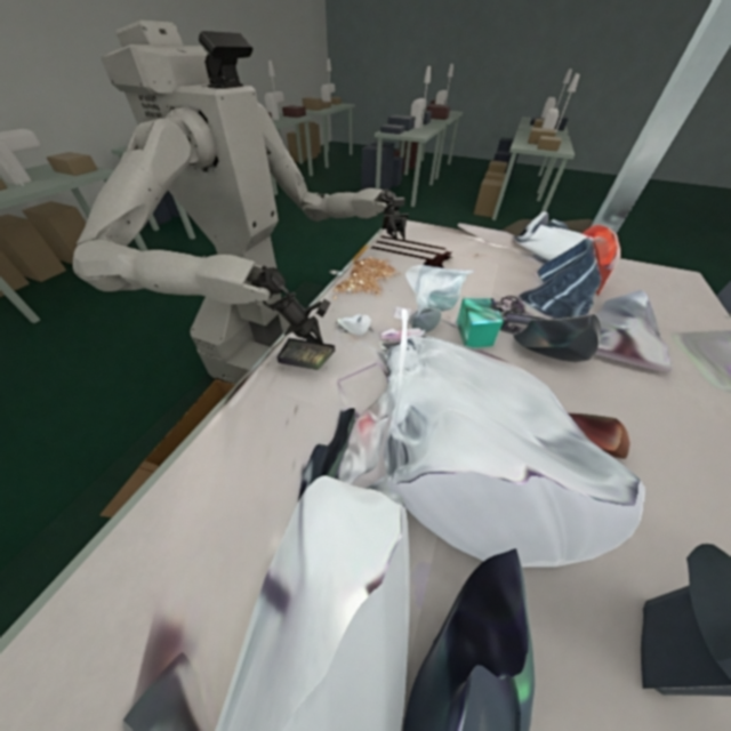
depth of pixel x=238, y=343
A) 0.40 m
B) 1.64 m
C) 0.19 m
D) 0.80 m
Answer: B
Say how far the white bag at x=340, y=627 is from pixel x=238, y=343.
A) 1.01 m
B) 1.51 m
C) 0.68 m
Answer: B
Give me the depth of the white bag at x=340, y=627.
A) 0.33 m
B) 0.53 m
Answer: A
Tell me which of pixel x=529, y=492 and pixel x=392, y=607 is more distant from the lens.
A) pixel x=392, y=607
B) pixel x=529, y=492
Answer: B
